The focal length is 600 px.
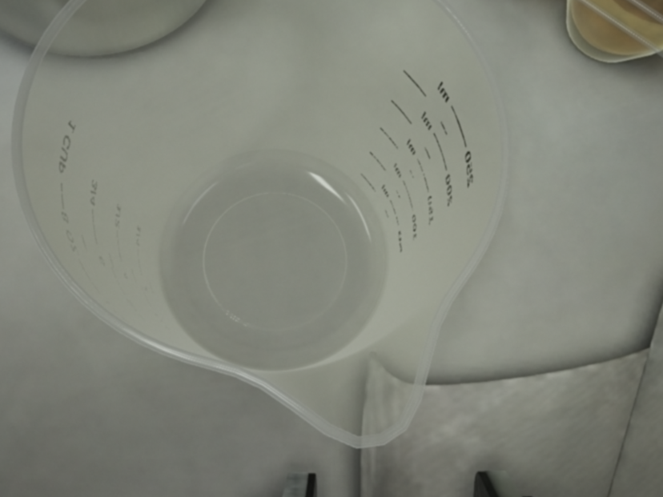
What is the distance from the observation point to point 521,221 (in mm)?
191

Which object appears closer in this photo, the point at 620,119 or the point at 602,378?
the point at 602,378

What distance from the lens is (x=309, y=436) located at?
0.17 metres

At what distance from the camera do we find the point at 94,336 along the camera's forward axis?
17.1cm

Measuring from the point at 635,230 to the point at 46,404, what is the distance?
18.6 centimetres

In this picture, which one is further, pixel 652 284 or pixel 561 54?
pixel 561 54

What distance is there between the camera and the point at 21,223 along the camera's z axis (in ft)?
0.58

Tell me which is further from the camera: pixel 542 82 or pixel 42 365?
pixel 542 82

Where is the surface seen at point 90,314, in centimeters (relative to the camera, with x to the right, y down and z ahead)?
(-6.9, 1.9, 17.2)

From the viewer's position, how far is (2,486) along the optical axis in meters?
0.16

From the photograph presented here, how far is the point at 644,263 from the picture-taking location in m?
0.19

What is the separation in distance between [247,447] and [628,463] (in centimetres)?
10.7

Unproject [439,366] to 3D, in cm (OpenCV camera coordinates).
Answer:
(3.2, 3.5, 17.6)

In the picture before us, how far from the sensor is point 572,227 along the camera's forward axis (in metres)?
0.19

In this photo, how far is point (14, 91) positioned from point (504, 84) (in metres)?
0.16

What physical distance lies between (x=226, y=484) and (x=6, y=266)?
89 mm

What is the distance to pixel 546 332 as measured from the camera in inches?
7.13

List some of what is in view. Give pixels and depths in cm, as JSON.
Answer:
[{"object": "clear measuring cup", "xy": [298, 202], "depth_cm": 18.5}]
